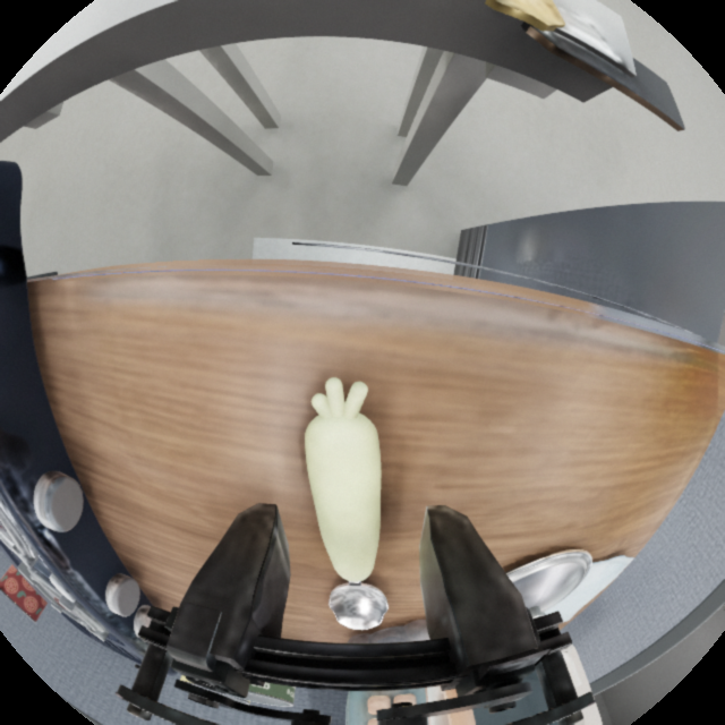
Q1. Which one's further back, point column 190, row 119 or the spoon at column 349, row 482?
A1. Point column 190, row 119

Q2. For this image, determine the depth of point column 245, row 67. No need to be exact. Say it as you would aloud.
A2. Fourteen inches

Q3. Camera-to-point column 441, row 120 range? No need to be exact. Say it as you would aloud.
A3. Twelve inches

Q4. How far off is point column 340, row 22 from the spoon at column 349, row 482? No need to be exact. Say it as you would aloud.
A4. Seven inches

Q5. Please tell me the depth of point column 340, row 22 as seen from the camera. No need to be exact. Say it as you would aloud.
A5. Three inches

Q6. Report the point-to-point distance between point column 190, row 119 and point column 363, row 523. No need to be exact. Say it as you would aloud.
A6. Twenty inches

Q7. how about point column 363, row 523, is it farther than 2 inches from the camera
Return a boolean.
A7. True

